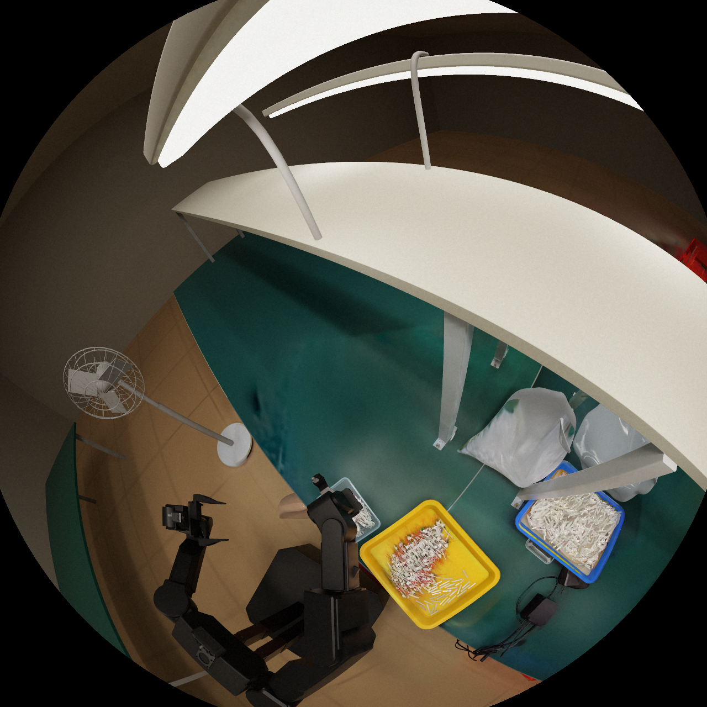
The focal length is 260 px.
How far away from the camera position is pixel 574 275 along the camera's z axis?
22.2 centimetres

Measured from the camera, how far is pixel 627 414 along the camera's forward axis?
0.453 feet

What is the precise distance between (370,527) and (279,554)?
2.640ft

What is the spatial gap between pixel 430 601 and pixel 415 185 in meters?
1.00

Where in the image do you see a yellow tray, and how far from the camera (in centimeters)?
(481, 564), 47.5 centimeters

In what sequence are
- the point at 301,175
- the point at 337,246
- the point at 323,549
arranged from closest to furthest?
1. the point at 337,246
2. the point at 323,549
3. the point at 301,175

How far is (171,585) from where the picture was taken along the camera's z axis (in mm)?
418

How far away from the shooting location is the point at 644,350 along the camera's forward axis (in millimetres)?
149

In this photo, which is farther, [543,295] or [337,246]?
[337,246]

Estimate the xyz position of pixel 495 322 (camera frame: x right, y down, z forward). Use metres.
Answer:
(0.135, -0.029, 0.222)

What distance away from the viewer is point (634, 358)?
15.1 cm

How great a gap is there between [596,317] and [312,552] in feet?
4.85

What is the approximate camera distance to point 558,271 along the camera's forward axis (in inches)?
9.10

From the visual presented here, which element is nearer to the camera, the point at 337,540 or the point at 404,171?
the point at 337,540

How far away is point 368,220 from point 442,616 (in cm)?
92.6

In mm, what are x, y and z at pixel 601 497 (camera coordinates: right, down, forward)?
(704, 410, 414)

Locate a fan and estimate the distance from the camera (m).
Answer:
[240, 443], 1.677 m

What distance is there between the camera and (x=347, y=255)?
0.34 meters

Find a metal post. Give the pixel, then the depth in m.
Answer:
[453, 350], 0.336 m

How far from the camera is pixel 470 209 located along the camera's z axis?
337 mm

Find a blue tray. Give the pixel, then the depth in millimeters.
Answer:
(522,516), 482 millimeters
